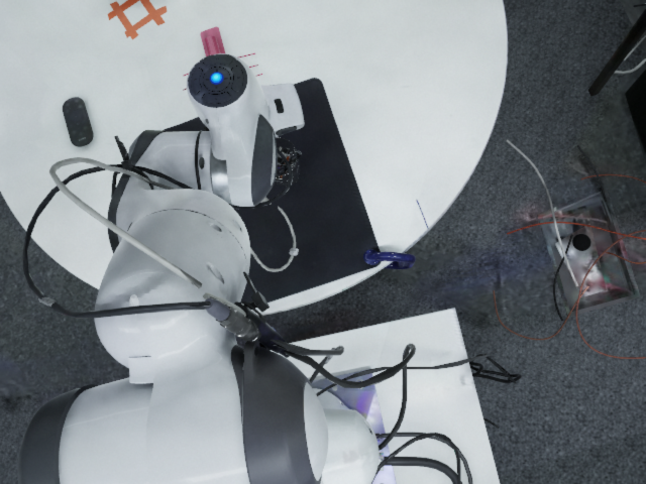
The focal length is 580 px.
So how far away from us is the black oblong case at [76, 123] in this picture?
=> 4.2 feet.
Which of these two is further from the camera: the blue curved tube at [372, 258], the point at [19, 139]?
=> The point at [19, 139].
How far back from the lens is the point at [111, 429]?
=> 1.3 feet.
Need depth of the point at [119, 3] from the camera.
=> 4.4 feet.
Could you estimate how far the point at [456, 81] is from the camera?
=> 4.0 feet.
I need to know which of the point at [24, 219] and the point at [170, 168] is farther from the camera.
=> The point at [24, 219].
